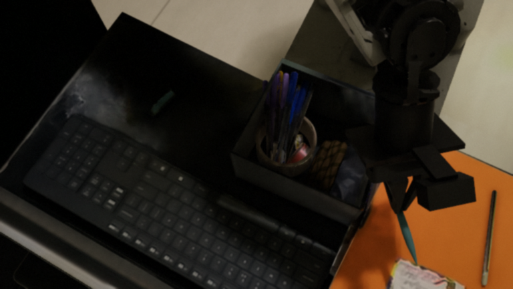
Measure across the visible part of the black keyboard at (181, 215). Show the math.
Physical size ≈ 12.8 cm
Opposite edges: (157, 261), (200, 179)
Size in pixels = √((200 - 157)² + (261 - 179)²) = 93 px
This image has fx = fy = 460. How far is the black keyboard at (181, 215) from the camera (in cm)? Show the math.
Distance from the camera = focal length × physical size / size in pixels = 460 × 12.8 / 93 = 63.3 cm
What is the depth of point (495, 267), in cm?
57.2
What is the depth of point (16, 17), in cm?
60.3
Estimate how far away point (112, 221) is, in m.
0.650
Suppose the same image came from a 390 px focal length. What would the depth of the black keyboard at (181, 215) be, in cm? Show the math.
Distance from the camera = focal length × physical size / size in pixels = 390 × 12.8 / 93 = 53.7 cm
